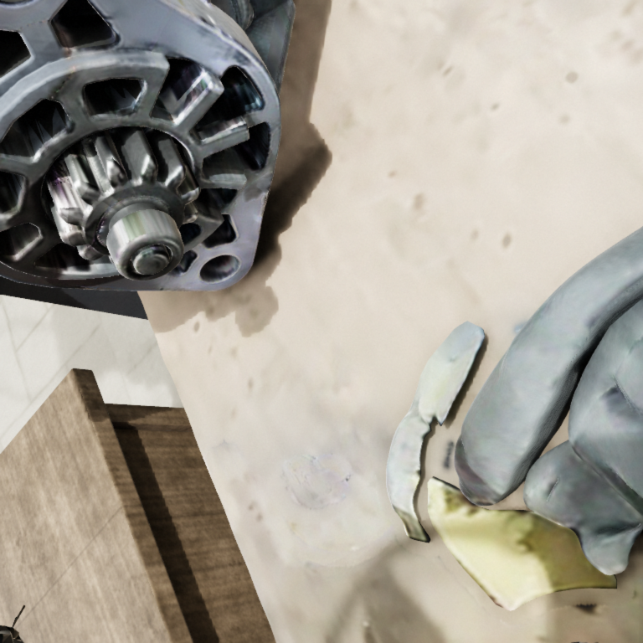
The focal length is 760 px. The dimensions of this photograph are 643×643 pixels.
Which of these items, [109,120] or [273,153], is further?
[273,153]

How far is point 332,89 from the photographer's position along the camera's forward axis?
0.298 m

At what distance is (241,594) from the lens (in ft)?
2.437

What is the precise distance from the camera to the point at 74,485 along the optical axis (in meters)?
0.728

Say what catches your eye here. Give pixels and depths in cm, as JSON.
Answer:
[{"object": "pale grey curved strip", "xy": [448, 365], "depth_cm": 24.4}]

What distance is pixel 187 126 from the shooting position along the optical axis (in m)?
0.229

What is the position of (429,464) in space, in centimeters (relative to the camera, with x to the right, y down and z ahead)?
(3.6, 4.7, 24.9)

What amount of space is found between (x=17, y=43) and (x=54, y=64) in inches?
0.47

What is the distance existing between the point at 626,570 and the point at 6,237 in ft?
0.699

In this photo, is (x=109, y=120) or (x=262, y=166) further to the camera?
(x=262, y=166)

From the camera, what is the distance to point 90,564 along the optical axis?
27.45 inches

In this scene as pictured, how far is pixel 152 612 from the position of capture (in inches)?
25.06

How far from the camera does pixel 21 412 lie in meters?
1.282

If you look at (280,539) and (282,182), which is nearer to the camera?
(280,539)

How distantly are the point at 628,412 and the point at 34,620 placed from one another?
70.5cm

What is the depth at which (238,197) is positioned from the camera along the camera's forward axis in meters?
0.272

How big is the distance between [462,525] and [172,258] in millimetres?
122

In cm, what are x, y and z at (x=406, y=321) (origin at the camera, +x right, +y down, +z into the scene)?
(2.9, 0.0, 26.2)
